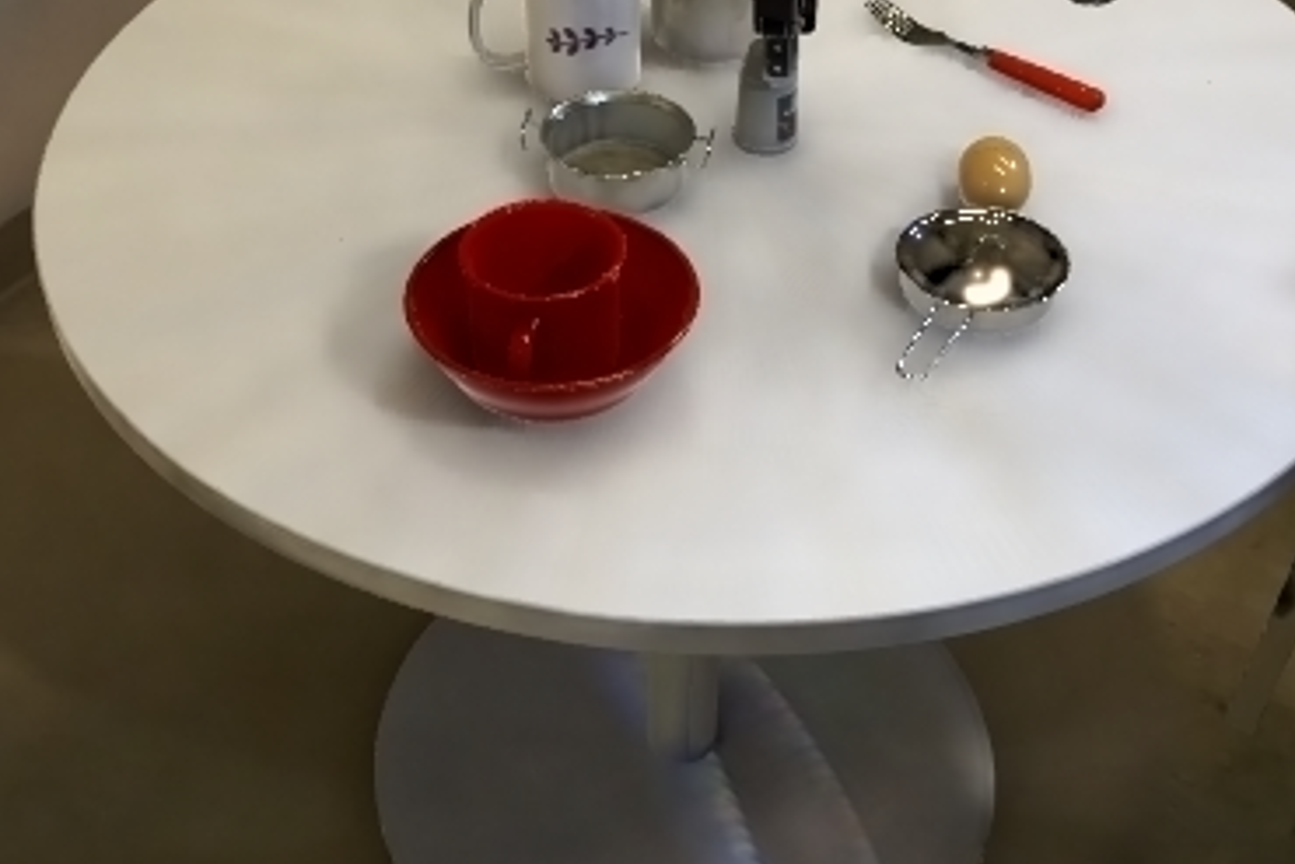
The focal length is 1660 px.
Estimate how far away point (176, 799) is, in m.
1.629
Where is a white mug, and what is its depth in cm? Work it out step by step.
Position in the image: (579, 8)
Opposite edges: (469, 12), (640, 12)
Apparent size = 640 - 469 = 171 px
Actual size ≈ 11.8 cm
Distance from the camera = focal length × actual size / apparent size = 1660 × 11.8 / 171 = 114.5 cm
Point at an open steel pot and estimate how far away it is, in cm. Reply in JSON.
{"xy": [603, 131], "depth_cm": 112.0}
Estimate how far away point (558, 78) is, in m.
1.153
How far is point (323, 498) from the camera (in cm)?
88.9
